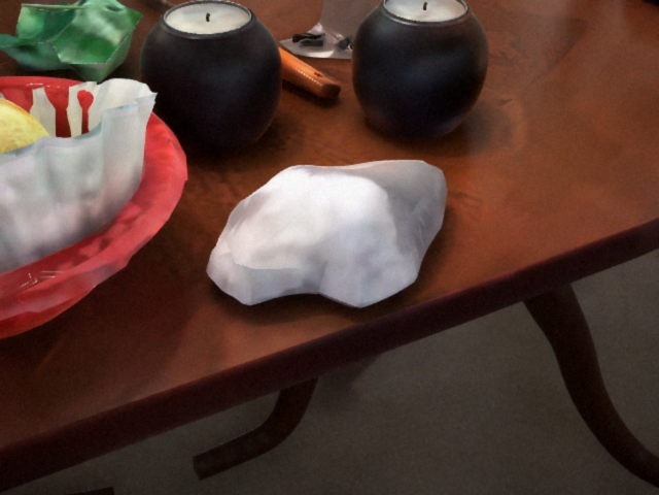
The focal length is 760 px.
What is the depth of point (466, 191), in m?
0.34
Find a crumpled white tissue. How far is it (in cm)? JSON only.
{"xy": [354, 246], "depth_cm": 26.7}
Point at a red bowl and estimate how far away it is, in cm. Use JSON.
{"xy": [37, 299], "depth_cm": 21.7}
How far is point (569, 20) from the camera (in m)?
0.50
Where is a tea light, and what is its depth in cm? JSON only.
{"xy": [224, 11], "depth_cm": 35.4}
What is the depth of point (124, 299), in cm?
28.3
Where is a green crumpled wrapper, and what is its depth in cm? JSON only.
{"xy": [39, 39], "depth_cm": 42.2}
